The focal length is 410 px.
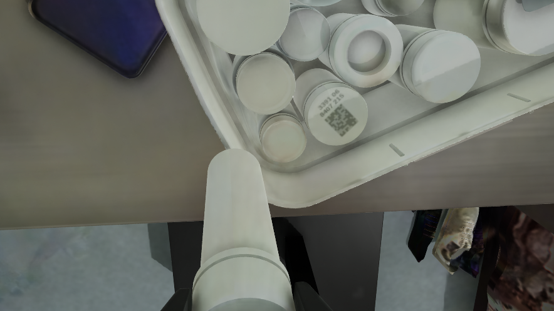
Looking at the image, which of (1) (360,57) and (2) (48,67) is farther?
(2) (48,67)

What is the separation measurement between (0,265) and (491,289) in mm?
1637

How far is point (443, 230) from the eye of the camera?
140.5 centimetres

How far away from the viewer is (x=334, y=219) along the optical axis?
46.31 inches

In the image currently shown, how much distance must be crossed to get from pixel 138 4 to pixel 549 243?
1231 millimetres

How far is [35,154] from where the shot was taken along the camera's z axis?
28.0 cm

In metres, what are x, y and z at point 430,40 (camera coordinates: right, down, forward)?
(0.075, -0.057, 0.205)

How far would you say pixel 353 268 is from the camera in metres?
1.242

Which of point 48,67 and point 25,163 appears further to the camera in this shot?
point 25,163

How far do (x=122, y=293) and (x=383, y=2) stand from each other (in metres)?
1.506

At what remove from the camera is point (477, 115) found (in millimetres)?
211

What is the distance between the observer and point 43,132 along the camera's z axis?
0.275 meters

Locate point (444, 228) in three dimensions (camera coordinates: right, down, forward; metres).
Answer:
(0.552, 0.242, 1.402)

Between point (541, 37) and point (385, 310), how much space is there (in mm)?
1579

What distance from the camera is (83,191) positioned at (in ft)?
0.960

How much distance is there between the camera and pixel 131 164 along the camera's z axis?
0.289 m

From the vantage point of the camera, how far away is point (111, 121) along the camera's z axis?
27.7 cm

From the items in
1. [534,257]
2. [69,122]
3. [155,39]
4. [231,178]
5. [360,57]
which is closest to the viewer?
[231,178]

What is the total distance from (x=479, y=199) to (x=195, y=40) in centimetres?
24.9

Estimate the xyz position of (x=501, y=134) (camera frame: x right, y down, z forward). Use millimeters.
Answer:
(163, -15, 309)

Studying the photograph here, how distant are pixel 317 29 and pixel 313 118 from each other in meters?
0.046

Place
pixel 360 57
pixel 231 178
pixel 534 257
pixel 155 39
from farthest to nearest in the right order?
1. pixel 534 257
2. pixel 155 39
3. pixel 360 57
4. pixel 231 178

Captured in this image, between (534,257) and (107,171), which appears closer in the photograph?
(107,171)
